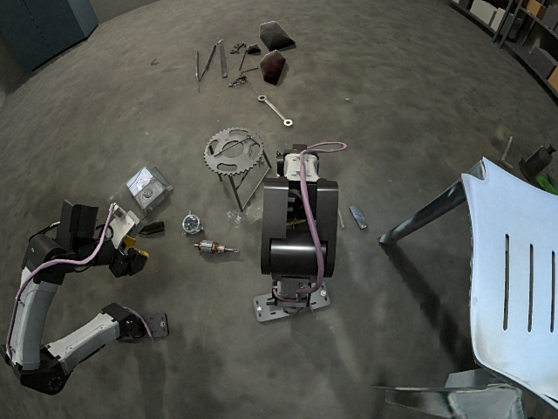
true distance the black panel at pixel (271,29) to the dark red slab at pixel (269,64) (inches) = 16.2
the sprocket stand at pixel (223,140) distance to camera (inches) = 25.5
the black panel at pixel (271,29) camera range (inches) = 48.5
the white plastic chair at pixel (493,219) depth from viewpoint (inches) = 11.1
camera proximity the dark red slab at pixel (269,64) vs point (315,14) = dark red slab at pixel (269,64)
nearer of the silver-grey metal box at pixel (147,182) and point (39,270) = point (39,270)
